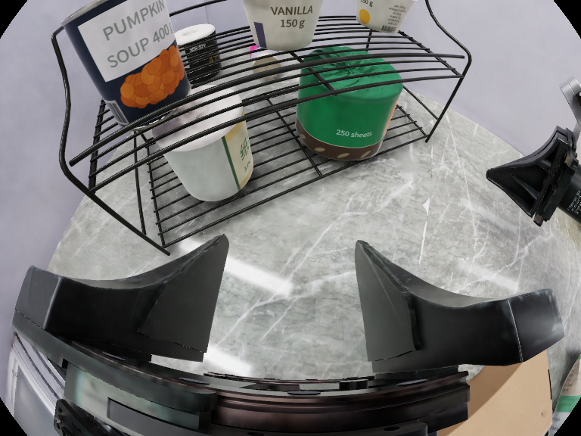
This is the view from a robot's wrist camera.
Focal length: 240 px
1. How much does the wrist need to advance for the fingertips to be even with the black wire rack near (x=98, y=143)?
The axial distance from the jaws to the black wire rack near (x=98, y=143) is 0.030 m.
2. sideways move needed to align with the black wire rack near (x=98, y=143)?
The side-to-side move that centers the gripper on the black wire rack near (x=98, y=143) is 0.130 m to the left.
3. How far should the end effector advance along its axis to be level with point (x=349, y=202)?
Only counting the approach direction, point (x=349, y=202) is forward of the fingertip plane by 0.115 m.
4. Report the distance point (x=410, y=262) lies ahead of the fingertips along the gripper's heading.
The approach depth from the fingertips to point (x=410, y=262) is about 0.040 m.
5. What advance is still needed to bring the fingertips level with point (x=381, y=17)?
Along the gripper's pointing direction, point (x=381, y=17) lies ahead of the fingertips by 0.270 m.
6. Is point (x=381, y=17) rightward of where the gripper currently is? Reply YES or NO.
YES
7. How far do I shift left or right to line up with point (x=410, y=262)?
To be in line with point (x=410, y=262), the fingertips should slide 0.145 m to the right.
